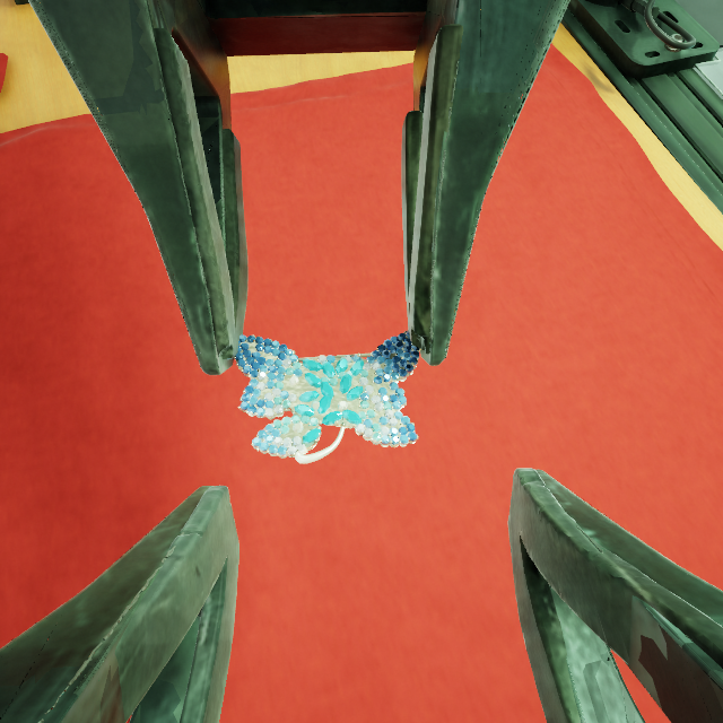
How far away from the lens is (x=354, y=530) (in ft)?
0.760

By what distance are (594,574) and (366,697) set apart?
173 mm

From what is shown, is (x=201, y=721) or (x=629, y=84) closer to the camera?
(x=201, y=721)

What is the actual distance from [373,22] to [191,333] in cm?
8.1

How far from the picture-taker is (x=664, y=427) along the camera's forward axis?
10.16 inches

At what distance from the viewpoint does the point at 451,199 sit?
0.093 m

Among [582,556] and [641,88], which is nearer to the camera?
[582,556]

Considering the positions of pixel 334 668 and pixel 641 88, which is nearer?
pixel 334 668

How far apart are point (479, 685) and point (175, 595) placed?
0.593 feet

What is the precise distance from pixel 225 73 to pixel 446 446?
0.174 metres

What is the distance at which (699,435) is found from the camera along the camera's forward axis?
25.7cm

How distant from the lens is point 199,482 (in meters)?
0.240

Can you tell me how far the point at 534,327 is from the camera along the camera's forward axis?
0.283 meters

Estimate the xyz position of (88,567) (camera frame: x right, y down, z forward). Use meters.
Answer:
(-0.109, 0.083, 0.222)

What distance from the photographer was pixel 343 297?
28.9 cm

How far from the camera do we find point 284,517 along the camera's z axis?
23.4cm

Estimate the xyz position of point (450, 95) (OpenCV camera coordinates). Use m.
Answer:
(0.014, -0.041, 0.085)

